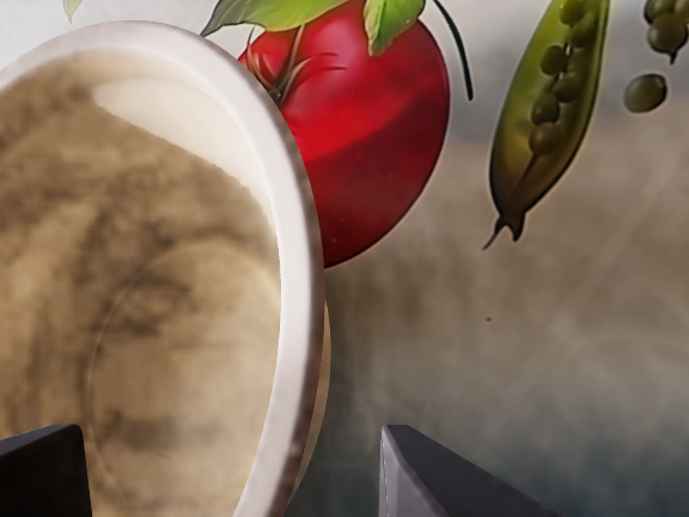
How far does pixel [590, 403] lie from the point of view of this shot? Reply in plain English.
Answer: Its depth is about 127 mm.
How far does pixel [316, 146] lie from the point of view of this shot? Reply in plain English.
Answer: Its depth is about 169 mm.
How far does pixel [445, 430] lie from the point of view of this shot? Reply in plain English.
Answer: Its depth is about 140 mm.
